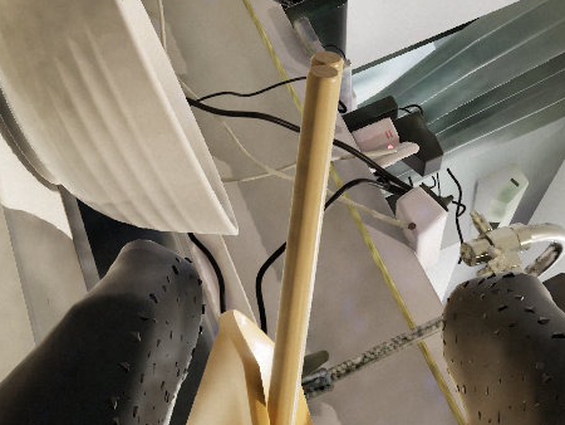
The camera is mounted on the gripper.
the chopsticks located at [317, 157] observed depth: 10.7 centimeters
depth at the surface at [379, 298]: 82.0 centimeters
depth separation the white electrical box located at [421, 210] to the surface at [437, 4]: 105.7 centimeters
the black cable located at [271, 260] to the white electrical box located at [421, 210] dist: 19.3 centimeters
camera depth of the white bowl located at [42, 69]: 22.3 centimeters
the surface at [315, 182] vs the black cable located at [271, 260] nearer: the surface at [315, 182]
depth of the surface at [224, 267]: 83.9 centimeters
